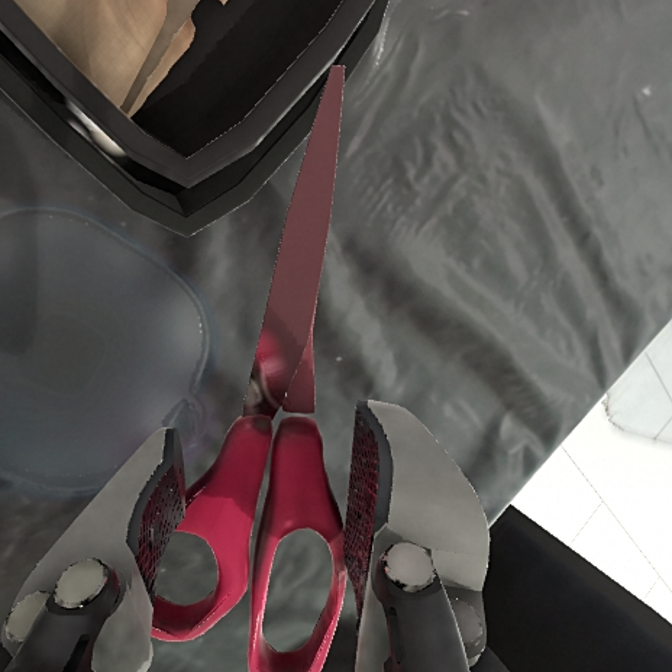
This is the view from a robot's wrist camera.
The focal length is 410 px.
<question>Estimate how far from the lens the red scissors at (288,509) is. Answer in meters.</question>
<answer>I'd say 0.114 meters.</answer>
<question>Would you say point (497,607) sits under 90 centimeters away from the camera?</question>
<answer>Yep</answer>
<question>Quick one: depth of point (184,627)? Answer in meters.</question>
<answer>0.117 meters or so.</answer>
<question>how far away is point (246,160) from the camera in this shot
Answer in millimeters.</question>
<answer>Point (246,160) sits about 203 millimeters away.</answer>
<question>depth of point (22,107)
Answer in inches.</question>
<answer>Its depth is about 6.0 inches.</answer>
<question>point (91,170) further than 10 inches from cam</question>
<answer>Nope</answer>
